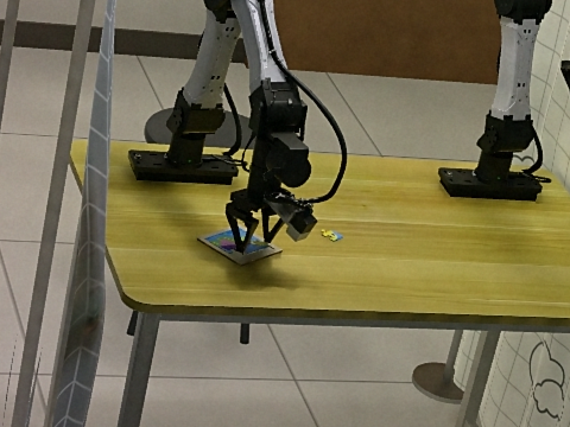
(1) Given the spot at pixel (539,412) and the spot at pixel (514,288), return the one closer to the camera. Reply in plain English.
Solution: Looks like the spot at pixel (514,288).
(2) Check whether the distance from the camera to the spot at pixel (108,349) exceeds 10 metres.
Solution: No.
(3) Looking at this photo, what's the depth of the sea turtle puzzle board at (248,257)? Reply in plain English.
Solution: Depth: 3.54 metres.
(4) The spot at pixel (324,403) and the spot at pixel (354,303): which of them is farther from the lens? Reply in plain English.
Solution: the spot at pixel (324,403)
